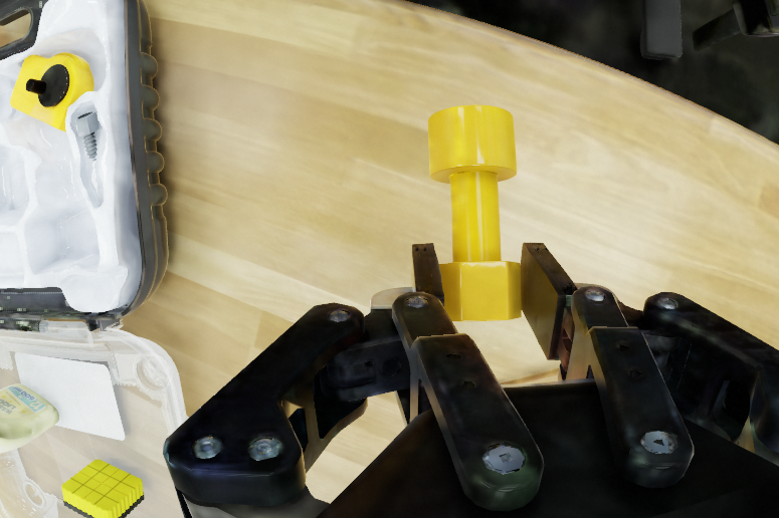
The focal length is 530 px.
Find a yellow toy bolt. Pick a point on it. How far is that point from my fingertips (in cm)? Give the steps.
Where the fingertips would meet: at (476, 269), depth ≈ 16.9 cm
Yellow toy bolt: at (476, 275), depth ≈ 15.4 cm
Ahead = object depth − fingertip depth = 15.4 − 16.9 = -1.5 cm
Right of the fingertips ≈ -0.3 cm
Down from the fingertips ≈ 0.2 cm
Straight-line distance = √(ahead² + right² + down²) = √((-1.5)² + (-0.3)² + 0.2²) = 1.5 cm
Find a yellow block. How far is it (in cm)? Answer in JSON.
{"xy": [106, 488], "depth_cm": 34.6}
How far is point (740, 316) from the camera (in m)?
0.266
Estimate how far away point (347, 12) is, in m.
0.282
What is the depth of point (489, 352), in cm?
30.3
